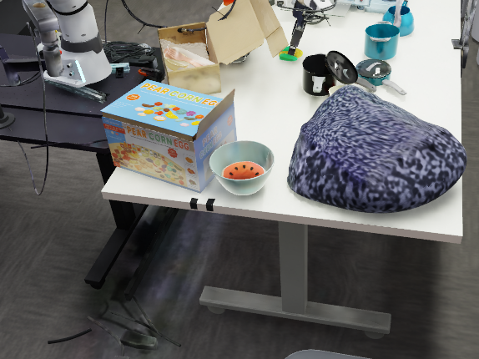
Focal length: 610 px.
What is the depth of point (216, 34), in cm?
193.2
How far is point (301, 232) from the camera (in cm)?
183.2
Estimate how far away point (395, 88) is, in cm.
185.9
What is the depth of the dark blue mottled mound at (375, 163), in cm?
149.8
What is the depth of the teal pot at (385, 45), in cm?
197.4
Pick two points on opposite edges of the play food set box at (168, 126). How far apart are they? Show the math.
True span ~ 26.2 cm
Edge pixels: (163, 181), (173, 86)
Span in pixels = sqrt((173 - 163)**2 + (181 - 86)**2) = 96 px
